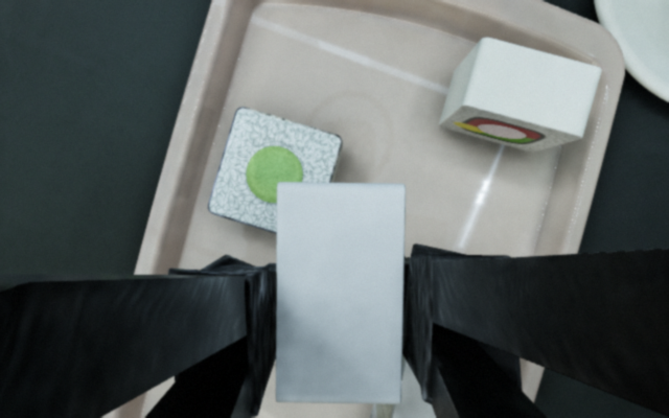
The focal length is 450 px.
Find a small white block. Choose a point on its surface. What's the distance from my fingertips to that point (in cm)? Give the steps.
Where the fingertips would meet: at (338, 269), depth: about 9.6 cm
Small white block: at (349, 312), depth: about 7.5 cm
Ahead = object depth - fingertip depth = 7.5 - 9.6 = -2.1 cm
Right of the fingertips: about 0.2 cm
Down from the fingertips: about 0.4 cm
Straight-line distance = sqrt(ahead^2 + right^2 + down^2) = sqrt((-2.1)^2 + 0.2^2 + 0.4^2) = 2.1 cm
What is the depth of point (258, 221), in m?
0.148
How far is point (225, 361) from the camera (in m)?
0.072
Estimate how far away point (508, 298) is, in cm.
4.5
